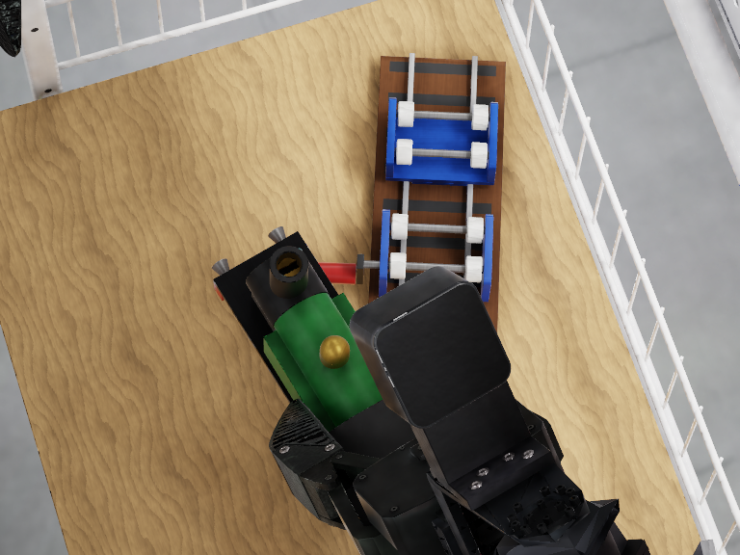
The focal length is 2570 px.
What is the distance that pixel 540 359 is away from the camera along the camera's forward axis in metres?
1.304

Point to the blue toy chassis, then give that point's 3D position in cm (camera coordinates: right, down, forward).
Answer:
(428, 146), at (3.0, -6.7, 132.3)

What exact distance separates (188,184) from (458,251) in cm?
14.6

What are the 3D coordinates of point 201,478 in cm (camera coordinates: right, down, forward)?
(-8.4, 10.0, 128.1)

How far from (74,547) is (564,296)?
0.279m

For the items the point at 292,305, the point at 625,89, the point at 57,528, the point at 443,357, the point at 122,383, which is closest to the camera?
the point at 443,357

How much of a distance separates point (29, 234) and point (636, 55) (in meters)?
1.164

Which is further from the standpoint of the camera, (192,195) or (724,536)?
(724,536)

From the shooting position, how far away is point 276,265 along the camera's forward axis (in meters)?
1.181

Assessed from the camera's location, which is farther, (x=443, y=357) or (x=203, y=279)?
(x=203, y=279)

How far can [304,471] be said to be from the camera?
1.134 meters

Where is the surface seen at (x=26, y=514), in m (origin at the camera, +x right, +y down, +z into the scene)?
(-0.299, 0.206, 2.237)

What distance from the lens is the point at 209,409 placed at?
1.294 m

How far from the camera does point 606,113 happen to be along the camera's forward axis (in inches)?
93.42

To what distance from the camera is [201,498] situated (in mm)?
1277

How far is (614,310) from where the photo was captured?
1334mm

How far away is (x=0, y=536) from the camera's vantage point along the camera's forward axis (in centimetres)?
223.0

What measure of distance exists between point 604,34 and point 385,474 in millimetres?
1374
